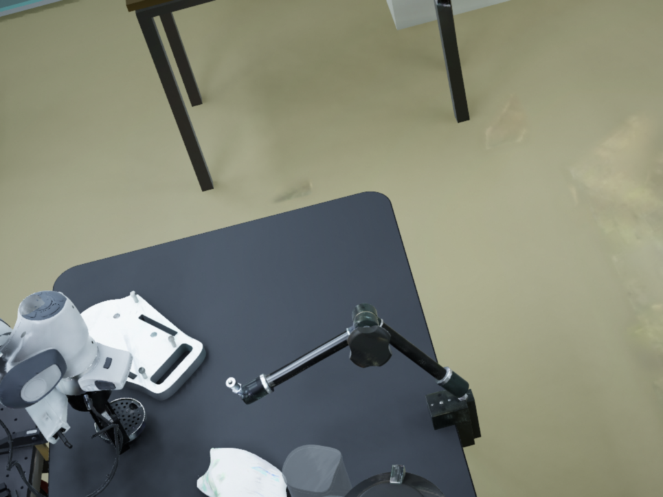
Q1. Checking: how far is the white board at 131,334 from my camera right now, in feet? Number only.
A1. 6.9

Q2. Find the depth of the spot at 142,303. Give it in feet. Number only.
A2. 7.1

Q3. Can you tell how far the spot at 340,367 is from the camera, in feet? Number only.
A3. 6.5

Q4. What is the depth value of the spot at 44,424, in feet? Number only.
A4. 5.8

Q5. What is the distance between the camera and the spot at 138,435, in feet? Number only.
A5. 6.3

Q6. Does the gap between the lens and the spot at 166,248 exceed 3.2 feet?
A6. yep

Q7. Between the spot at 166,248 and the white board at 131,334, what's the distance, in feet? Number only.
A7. 0.8

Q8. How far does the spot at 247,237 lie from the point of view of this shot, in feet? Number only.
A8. 7.4

